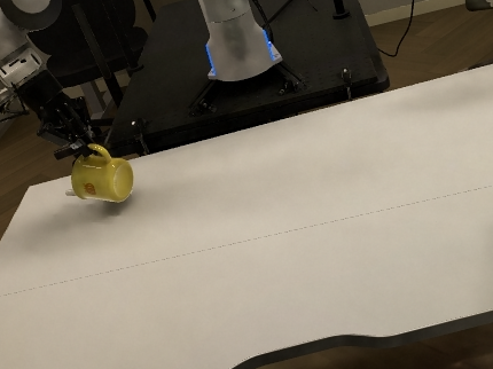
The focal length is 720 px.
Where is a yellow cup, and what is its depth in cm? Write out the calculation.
Pixel: (116, 178)
Endpoints: (72, 170), (133, 175)
Size in the image = √((133 − 72)² + (175 − 170)²) = 61 px
Real size ≈ 11.8 cm
Depth = focal length × real size ÷ size in the image = 720 × 11.8 ÷ 61 = 139.3 cm
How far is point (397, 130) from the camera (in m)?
1.474
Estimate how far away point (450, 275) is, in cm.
105.7
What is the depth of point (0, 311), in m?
1.257
